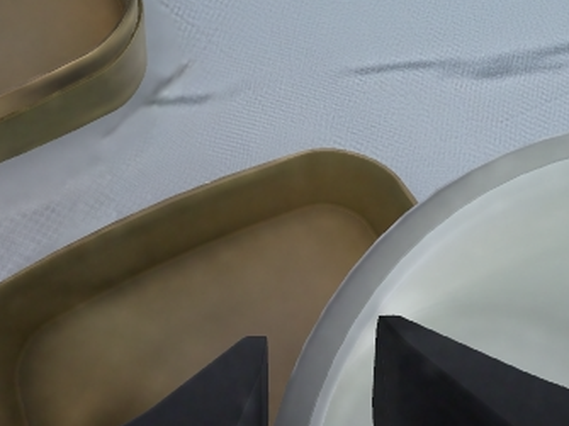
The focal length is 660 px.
Prompt: How far does the camera sit from pixel [357, 409]? I need it in cm. Just the number.
Response: 13.9

Prompt: Pixel [33, 56] or pixel [399, 184], farther from camera?
Response: pixel [33, 56]

Prompt: is pixel [364, 308] behind the gold container seen at [101, 95] depth-wise
Response: no

Prompt: please estimate depth for pixel [106, 99]
I need it in cm. Just the number.
Response: 27.0

Prompt: How far do you reckon pixel [508, 168] is from the gold container seen at [101, 95]? I need it in cm. Just the number.
Response: 22.2

